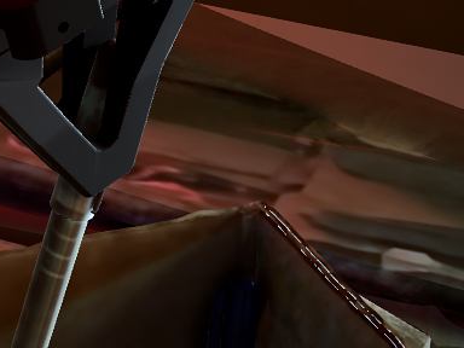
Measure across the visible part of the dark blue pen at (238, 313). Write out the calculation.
Actual span ≈ 1.3 cm
Edges: (210, 312), (257, 315)
Span in pixels = sqrt((257 - 210)^2 + (315 - 312)^2) = 47 px
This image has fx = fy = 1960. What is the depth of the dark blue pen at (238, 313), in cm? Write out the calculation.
Distance = focal length * actual span / span in pixels = 1960 * 1.3 / 47 = 54.2 cm
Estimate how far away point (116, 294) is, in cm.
53.9
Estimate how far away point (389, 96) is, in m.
0.932
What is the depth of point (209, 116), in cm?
91.1
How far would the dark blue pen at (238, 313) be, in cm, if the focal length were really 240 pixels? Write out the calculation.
Distance = focal length * actual span / span in pixels = 240 * 1.3 / 47 = 6.6 cm
